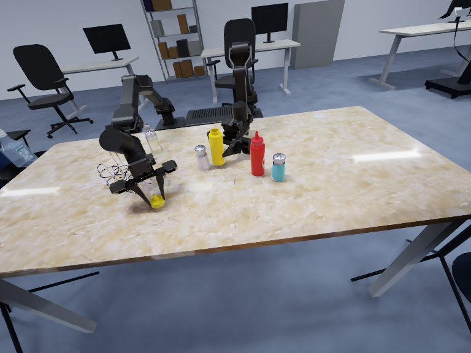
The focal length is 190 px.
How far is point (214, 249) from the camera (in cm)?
46.8
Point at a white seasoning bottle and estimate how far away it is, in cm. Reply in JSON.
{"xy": [204, 161], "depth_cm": 67.5}
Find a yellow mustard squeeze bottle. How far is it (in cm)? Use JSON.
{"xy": [214, 133], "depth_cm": 62.0}
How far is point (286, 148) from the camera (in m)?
0.76
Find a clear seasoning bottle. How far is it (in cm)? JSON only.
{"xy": [155, 151], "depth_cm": 80.3}
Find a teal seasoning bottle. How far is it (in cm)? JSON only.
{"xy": [278, 171], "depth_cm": 58.8}
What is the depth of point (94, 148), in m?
0.91
